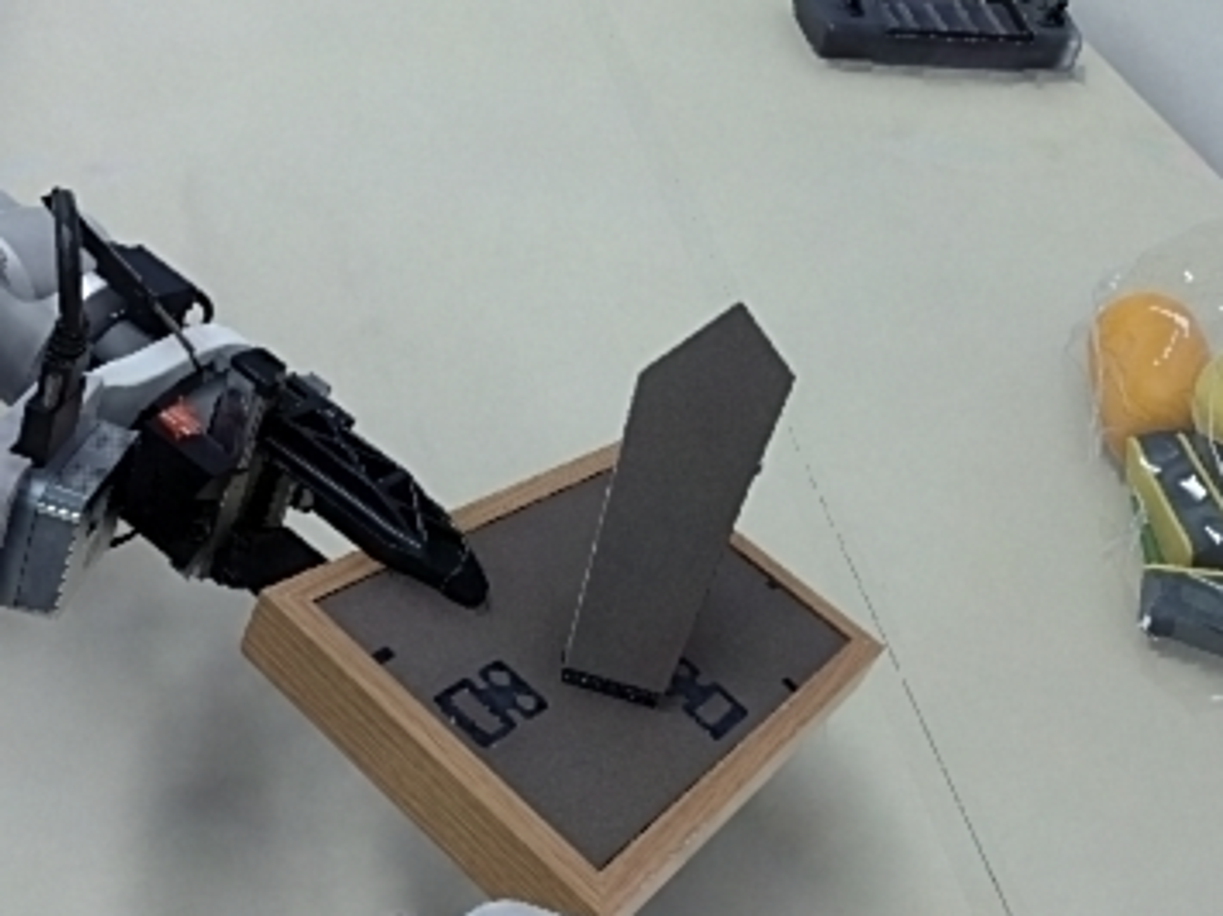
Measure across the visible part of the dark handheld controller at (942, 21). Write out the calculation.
Real size ≈ 22.3 cm
Edge pixels: (792, 10), (1081, 32)
Size in pixels = √((1081 − 792)² + (32 − 10)²) = 290 px
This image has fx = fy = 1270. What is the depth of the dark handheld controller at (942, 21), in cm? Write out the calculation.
Distance = focal length × real size ÷ size in pixels = 1270 × 22.3 ÷ 290 = 97.7 cm
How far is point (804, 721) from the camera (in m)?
0.38
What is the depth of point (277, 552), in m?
0.39
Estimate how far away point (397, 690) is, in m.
0.32
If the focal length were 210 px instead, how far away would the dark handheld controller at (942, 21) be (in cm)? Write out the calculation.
Distance = focal length × real size ÷ size in pixels = 210 × 22.3 ÷ 290 = 16.1 cm
